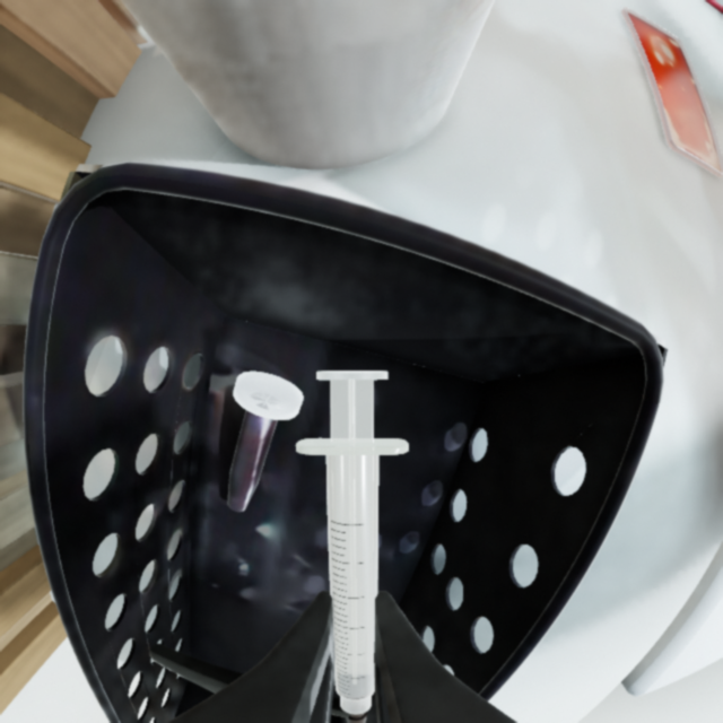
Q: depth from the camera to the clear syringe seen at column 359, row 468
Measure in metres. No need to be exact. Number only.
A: 0.06
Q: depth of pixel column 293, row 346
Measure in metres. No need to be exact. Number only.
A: 0.13
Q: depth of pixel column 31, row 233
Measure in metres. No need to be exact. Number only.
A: 0.12
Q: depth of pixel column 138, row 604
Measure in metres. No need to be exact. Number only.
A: 0.09
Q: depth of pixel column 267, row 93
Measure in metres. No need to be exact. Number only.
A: 0.07
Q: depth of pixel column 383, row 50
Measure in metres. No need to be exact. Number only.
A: 0.06
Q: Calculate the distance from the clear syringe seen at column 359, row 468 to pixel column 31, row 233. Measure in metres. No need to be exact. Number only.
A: 0.20
